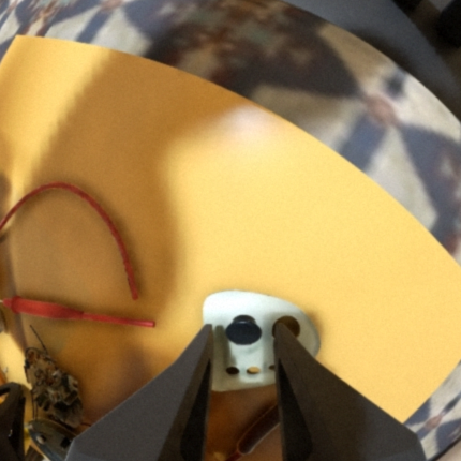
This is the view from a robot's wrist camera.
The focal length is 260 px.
For alignment with the red test probe @ (24, 308), what lateral step should the arm take (inches)? Just the number. Positive means right.
=> -6.0
Say whether the point at (87, 309) is less than 8.2 inches from the pincer tips. Yes or no?
=> Yes.
L/R offset to the point at (253, 329) from the tips (inches)? Just the number. Positive means right.
=> 0.2
